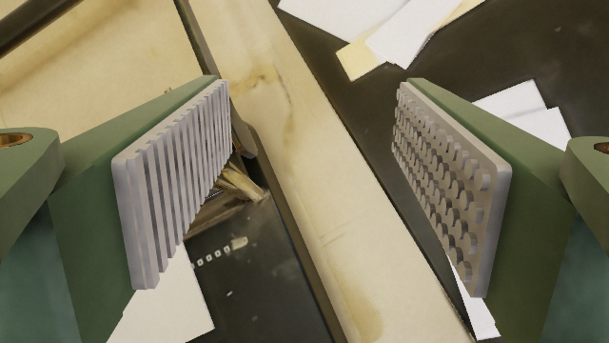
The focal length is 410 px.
> What's the range from the camera to the white paper strip near 411,27? Report lengths in centimetres.
About 34 cm.
> If I drew a straight line from the yellow paper strip near 354,53 to the white paper strip near 411,27, how long would it be? Report lengths in centimetres.
About 5 cm.
> Any idea how far the point at 479,144 is from the point at 40,321? Report lengths in centimetres.
About 6 cm.
> Seen from the camera, which is farther off, the point at 168,110 or the yellow paper strip near 354,53?
The yellow paper strip near 354,53.
